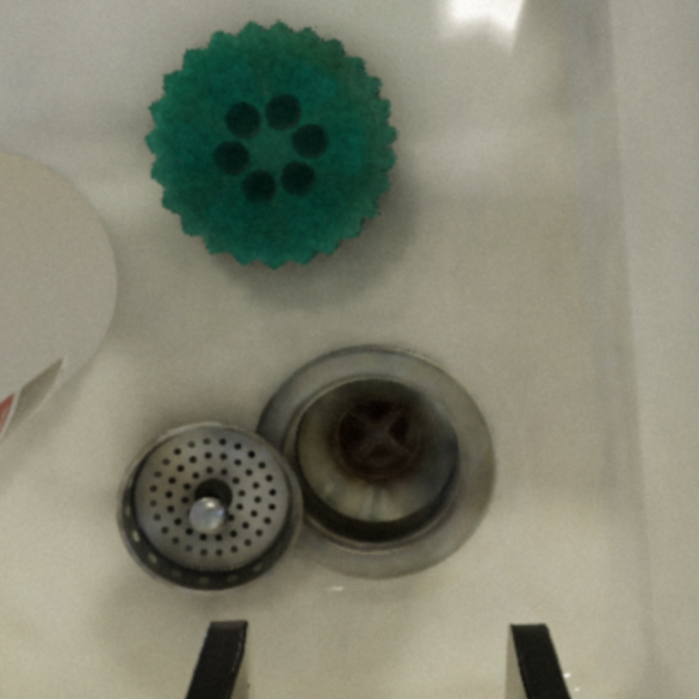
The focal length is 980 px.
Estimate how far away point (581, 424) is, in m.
0.45
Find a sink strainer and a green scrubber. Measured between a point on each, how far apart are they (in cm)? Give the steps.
Sink strainer: at (197, 505), depth ~ 43.0 cm
Green scrubber: at (238, 157), depth ~ 40.1 cm
Difference across the image ~ 14.7 cm
Depth difference = 43.0 - 40.1 = 2.9 cm
Distance = sqrt(difference across the image**2 + depth difference**2) = sqrt(14.7**2 + 2.9**2) = 15.0 cm
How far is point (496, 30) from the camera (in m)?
0.41
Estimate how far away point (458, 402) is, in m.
0.46
